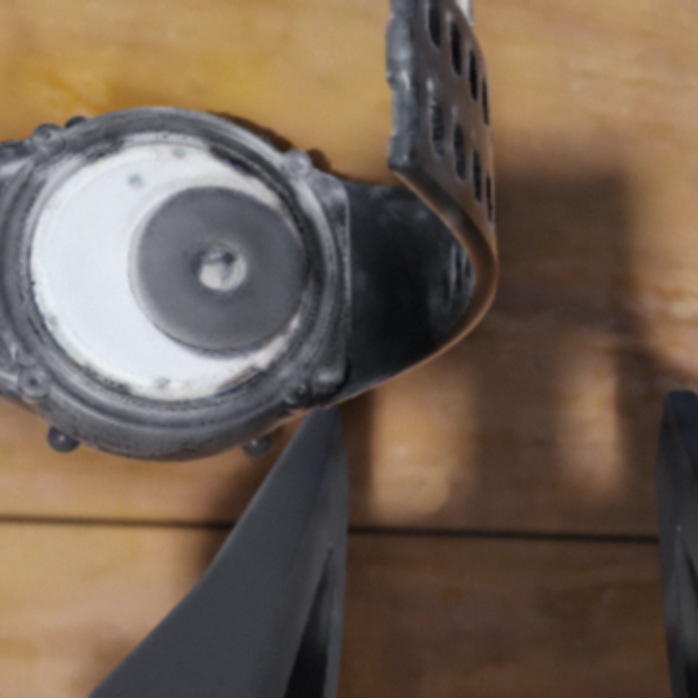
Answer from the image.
Input: The round disc at [218, 287] left of the gripper?
Output: yep
Input: The point at [183, 274] left of the gripper?
Output: yep
Input: The point at [70, 175] left of the gripper?
Output: yep
Input: The point at [390, 192] left of the gripper?
Output: yep
Input: How far does the TCP still need to travel forward to reach the level of the point at [70, 175] in cm?
Output: 3.7
